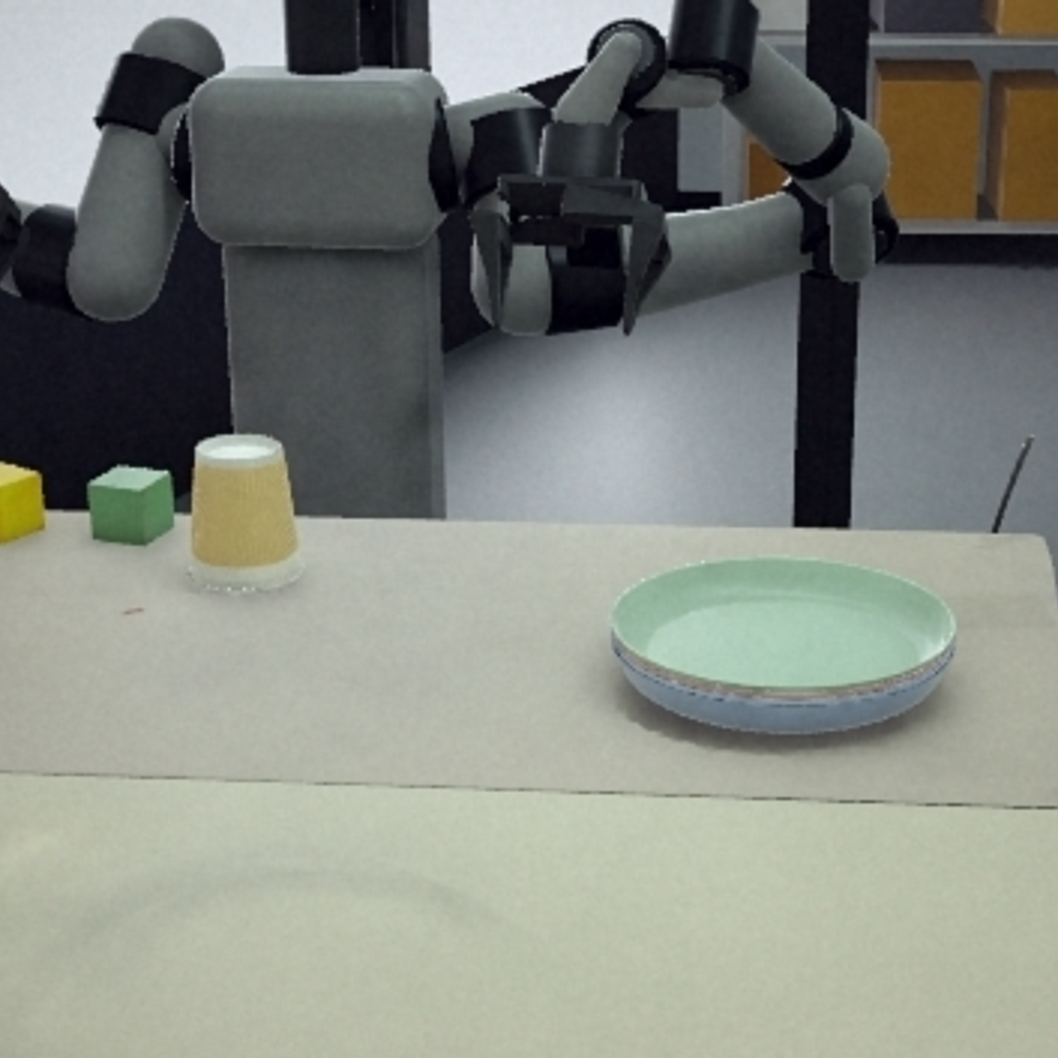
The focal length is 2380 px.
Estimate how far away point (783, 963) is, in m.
1.031
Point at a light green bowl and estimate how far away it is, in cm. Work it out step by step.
Pixel: (663, 612)
Opposite edges: (611, 624), (956, 624)
Size in pixels = 956 - 611 = 345 px
Physical size ≈ 19.0 cm
Distance from the camera = focal length · physical size / size in pixels = 2380 · 19.0 / 345 = 131.1 cm
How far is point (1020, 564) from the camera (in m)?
1.481
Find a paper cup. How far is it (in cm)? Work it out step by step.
Pixel: (226, 484)
Opposite edges: (247, 435), (247, 592)
Size in pixels = 592 - 435 = 157 px
Physical size ≈ 9.9 cm
Distance from the camera = focal length · physical size / size in pixels = 2380 · 9.9 / 157 = 150.1 cm
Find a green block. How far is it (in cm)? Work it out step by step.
Pixel: (115, 505)
Opposite edges: (89, 506), (173, 506)
Size in pixels = 173 - 89 = 84 px
Physical size ≈ 5.3 cm
Distance from the camera = focal length · physical size / size in pixels = 2380 · 5.3 / 84 = 150.2 cm
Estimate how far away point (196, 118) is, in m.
1.882
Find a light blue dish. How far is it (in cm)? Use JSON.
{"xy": [738, 714], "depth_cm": 123.4}
